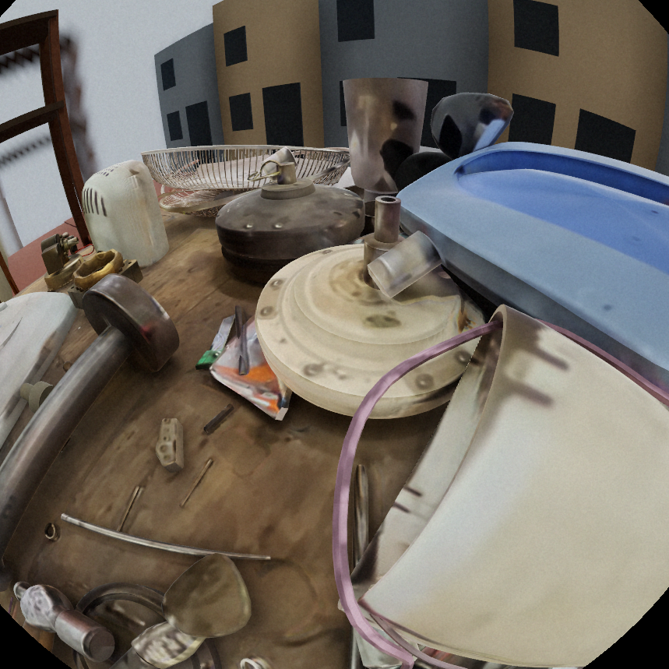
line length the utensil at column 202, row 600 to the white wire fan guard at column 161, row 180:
50.8 cm
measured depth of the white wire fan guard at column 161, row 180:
37.8 cm
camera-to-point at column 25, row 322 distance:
20.6 cm
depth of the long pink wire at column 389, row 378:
8.4 cm
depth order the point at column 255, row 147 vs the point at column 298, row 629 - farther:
the point at column 255, row 147
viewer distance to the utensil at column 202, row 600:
8.4 cm
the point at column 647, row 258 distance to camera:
8.4 cm
